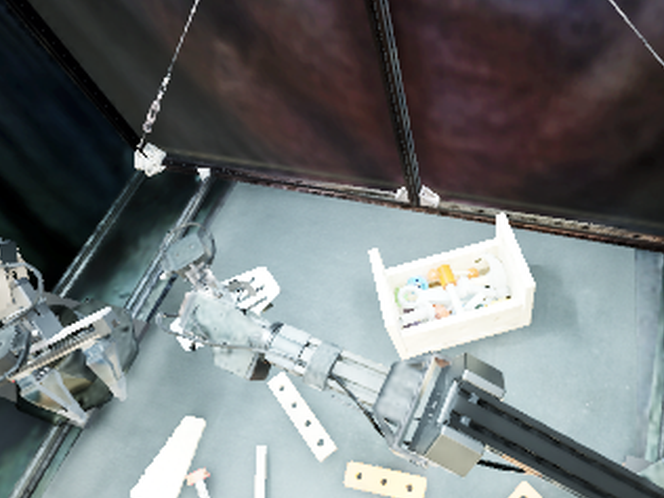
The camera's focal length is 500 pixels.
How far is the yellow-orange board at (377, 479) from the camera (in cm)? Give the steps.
Physical size ≈ 10.9 cm
Edges: (346, 473), (424, 490)
Size in the image = √((424 − 346)² + (490 − 473)²) = 80 px
Distance from the camera = focal length × physical size ÷ size in the image = 500 × 10.9 ÷ 80 = 68.1 cm
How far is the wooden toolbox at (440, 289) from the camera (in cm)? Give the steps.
Physical size ≈ 20.3 cm
Edges: (380, 306), (526, 266)
Size in the image = √((526 − 380)² + (306 − 266)²) = 151 px
Distance from the camera = focal length × physical size ÷ size in the image = 500 × 20.3 ÷ 151 = 67.2 cm
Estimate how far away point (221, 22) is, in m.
0.686
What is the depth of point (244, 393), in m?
0.774
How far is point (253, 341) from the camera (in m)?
0.527
